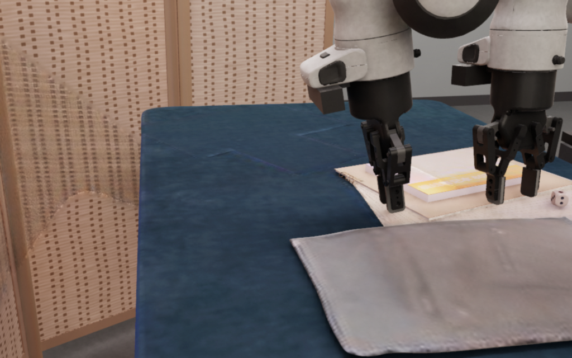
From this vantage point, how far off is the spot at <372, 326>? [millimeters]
530 mm
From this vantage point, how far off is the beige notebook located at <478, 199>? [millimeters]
827 mm
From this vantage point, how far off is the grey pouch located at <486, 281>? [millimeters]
588 mm
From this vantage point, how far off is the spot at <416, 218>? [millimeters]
769 mm
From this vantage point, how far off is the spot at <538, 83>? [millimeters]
719 mm
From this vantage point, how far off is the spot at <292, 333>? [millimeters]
533 mm
